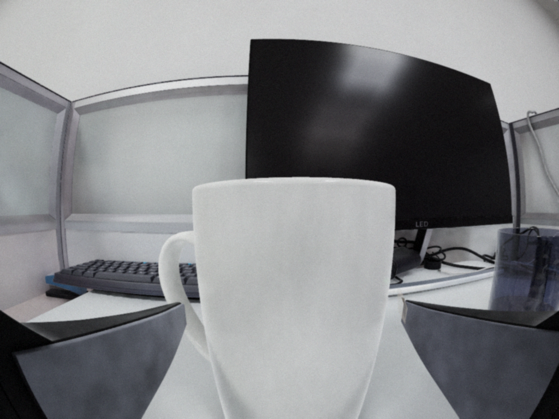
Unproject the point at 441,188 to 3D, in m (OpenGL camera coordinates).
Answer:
(0.271, 0.035, -0.341)

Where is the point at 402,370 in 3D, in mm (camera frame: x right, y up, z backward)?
(90, -118, -134)

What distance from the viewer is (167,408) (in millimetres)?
99

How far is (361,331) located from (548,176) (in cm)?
72.8

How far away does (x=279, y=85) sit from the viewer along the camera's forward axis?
33.8 centimetres

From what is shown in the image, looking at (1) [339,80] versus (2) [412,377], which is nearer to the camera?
(2) [412,377]

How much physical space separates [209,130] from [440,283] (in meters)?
0.465

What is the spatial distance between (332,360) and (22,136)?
58.5 cm

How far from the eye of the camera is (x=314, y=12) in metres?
0.459

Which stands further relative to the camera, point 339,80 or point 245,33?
point 245,33

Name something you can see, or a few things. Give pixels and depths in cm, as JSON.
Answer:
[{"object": "black keyboard", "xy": [116, 273], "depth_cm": 28.5}, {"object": "white cup", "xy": [267, 256], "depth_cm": 6.2}]

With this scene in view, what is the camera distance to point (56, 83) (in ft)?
1.356

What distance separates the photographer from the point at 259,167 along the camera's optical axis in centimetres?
33.3

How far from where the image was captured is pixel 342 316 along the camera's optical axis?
0.063 meters

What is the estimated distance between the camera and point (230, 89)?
16.45 inches

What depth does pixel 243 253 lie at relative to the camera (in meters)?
0.064

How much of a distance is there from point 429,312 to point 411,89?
0.416m

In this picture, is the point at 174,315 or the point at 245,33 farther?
the point at 245,33
